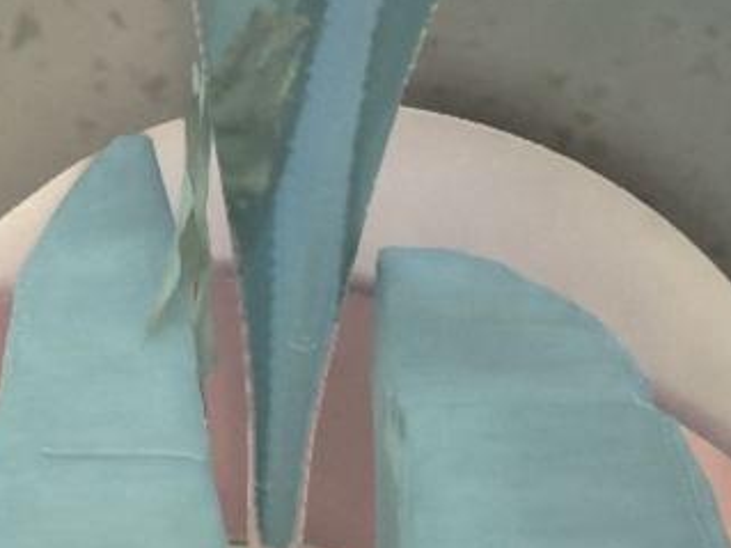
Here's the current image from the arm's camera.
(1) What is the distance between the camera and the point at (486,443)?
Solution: 100mm.
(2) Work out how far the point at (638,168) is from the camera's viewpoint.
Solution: 207mm.
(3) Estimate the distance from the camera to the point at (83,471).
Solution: 101mm.
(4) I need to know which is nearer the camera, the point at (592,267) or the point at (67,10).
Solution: The point at (592,267).
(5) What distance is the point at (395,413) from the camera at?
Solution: 105mm.
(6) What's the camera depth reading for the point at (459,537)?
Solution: 95mm.
